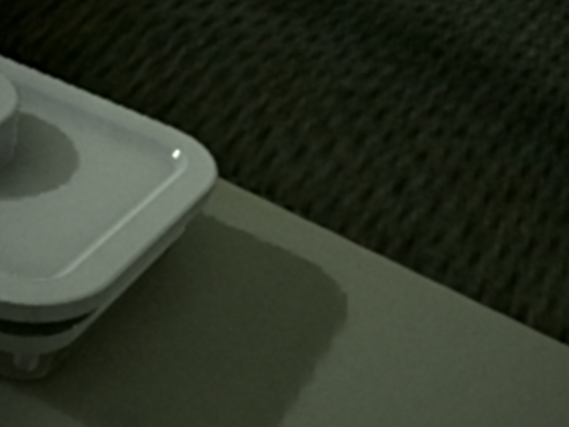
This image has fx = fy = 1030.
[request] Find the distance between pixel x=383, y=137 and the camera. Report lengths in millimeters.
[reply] around 534 mm
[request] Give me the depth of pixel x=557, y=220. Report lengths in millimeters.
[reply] around 536 mm
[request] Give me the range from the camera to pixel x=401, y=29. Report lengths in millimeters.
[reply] around 639 mm
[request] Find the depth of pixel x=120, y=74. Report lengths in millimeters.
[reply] around 519 mm
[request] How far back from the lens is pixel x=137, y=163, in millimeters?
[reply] around 311 mm
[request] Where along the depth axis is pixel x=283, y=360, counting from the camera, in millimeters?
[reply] around 304 mm
